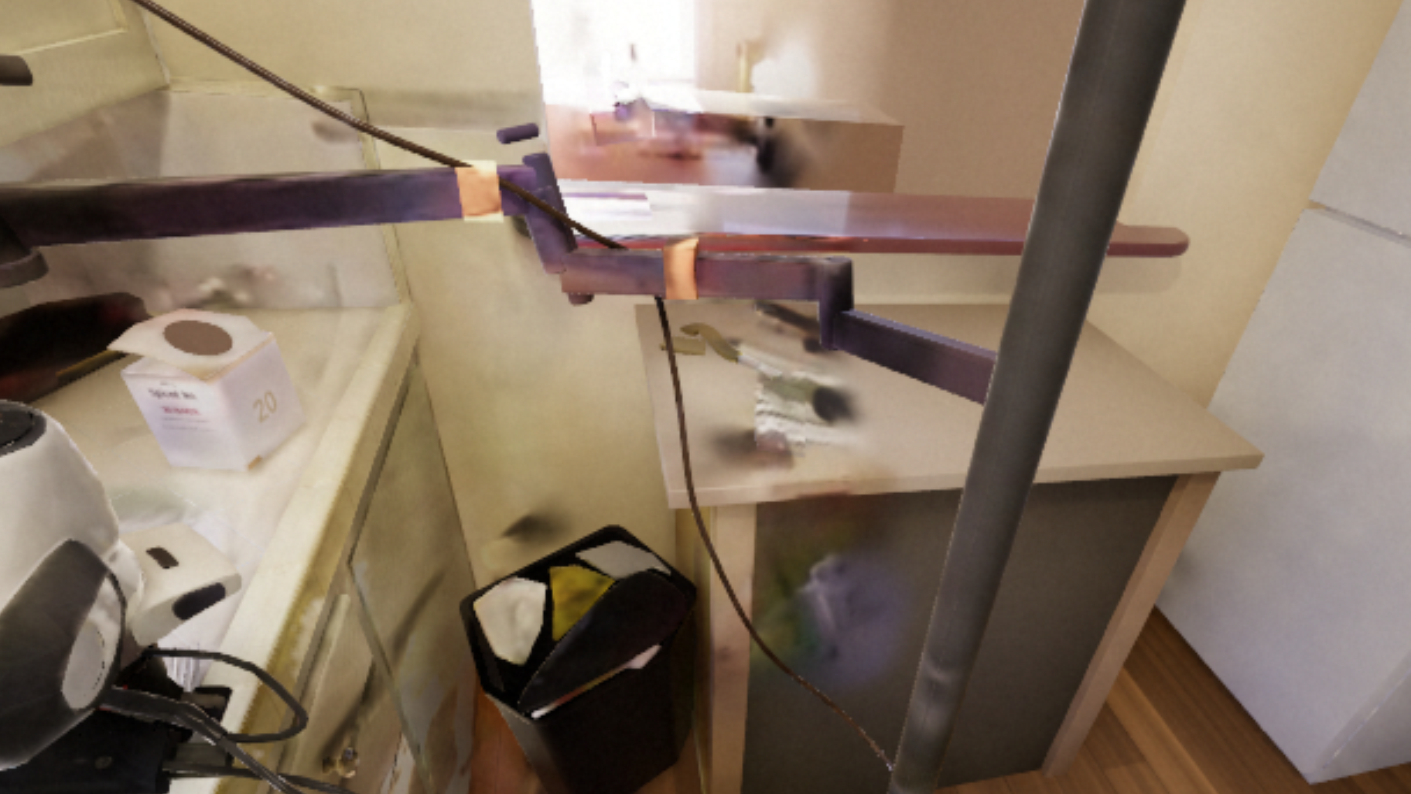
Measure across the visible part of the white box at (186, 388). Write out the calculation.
Physical size ≈ 17.3 cm
Opposite edges: (153, 435), (238, 315)
Size in pixels = √((238 − 153)² + (435 − 315)²) = 147 px
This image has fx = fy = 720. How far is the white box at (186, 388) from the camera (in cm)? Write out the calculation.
Depth = focal length × physical size ÷ size in pixels = 720 × 17.3 ÷ 147 = 84.7 cm
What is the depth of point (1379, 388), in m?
1.473
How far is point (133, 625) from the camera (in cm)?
44.0
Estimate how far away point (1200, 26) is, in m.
1.375
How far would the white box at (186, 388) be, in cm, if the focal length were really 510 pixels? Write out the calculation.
Depth = focal length × physical size ÷ size in pixels = 510 × 17.3 ÷ 147 = 60.0 cm
